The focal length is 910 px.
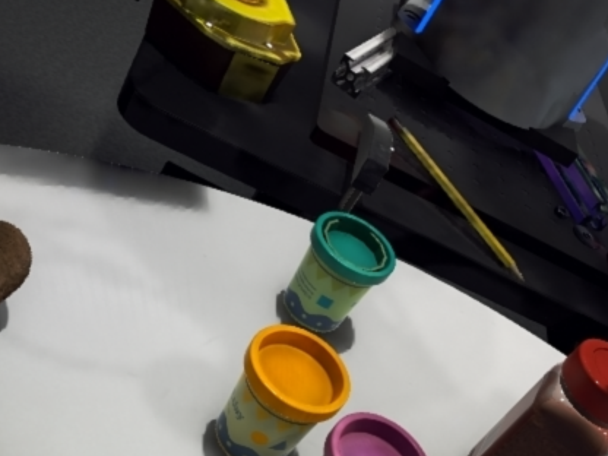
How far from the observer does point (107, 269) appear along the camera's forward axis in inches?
18.77

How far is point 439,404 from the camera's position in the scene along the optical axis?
20.56 inches

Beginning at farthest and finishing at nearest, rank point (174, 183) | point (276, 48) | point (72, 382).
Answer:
point (276, 48) > point (174, 183) > point (72, 382)

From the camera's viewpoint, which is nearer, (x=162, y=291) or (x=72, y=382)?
(x=72, y=382)

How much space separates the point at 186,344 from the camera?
1.519 feet

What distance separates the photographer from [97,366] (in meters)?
0.42

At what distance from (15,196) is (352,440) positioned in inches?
8.88

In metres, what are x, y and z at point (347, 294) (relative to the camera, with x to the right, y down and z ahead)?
(0.024, 0.037, 0.497)

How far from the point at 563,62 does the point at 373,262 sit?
294 millimetres

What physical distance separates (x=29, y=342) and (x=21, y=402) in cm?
3.5

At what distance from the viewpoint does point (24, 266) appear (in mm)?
399

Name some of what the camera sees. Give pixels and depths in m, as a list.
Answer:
- yellow pencil (401, 132): 0.664 m
- yellow emergency stop button (233, 31): 0.621 m

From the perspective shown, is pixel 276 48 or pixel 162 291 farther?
pixel 276 48

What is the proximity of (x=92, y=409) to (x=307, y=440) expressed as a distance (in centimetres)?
11.1

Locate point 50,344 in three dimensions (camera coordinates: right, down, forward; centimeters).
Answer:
(-11.9, 5.4, 42.2)

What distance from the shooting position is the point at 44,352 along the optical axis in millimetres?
416

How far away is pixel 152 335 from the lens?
0.46 meters

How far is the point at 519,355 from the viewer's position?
0.60 m
